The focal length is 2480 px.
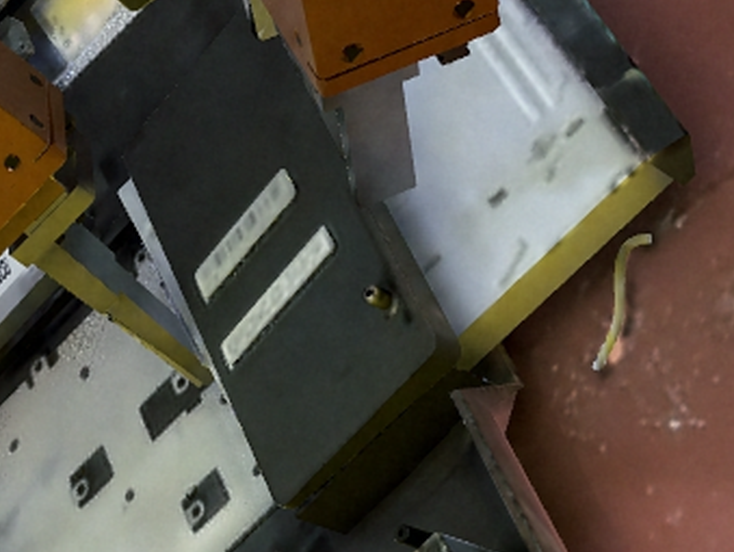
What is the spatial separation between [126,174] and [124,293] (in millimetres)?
92

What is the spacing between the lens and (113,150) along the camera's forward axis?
768mm

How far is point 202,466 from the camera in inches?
27.52

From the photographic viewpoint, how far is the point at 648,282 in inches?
24.59

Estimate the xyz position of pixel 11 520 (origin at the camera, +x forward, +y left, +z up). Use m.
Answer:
(0.748, 0.107, -0.074)

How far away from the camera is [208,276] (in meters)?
0.684

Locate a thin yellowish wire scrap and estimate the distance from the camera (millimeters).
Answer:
[618,282], 627 millimeters

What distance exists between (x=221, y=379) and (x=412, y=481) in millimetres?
62

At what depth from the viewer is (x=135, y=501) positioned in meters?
0.713

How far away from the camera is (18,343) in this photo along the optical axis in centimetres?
76.4

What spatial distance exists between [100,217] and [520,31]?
0.171 metres

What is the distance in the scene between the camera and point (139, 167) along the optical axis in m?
0.721

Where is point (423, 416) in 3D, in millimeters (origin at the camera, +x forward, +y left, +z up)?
(631, -14, -36)

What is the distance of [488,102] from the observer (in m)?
0.650

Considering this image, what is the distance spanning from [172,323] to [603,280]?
128 mm
